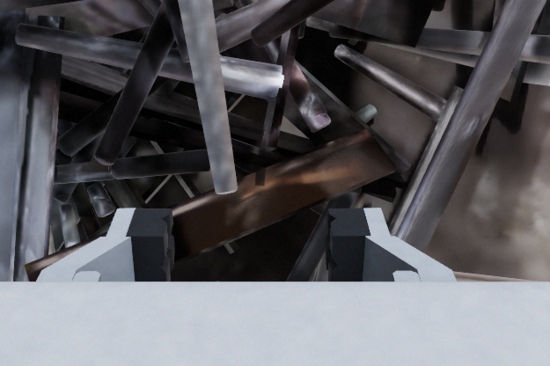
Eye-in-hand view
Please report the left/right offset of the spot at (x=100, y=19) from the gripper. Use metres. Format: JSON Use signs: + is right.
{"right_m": -0.104}
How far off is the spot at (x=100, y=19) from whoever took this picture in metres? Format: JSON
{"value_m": 0.458}
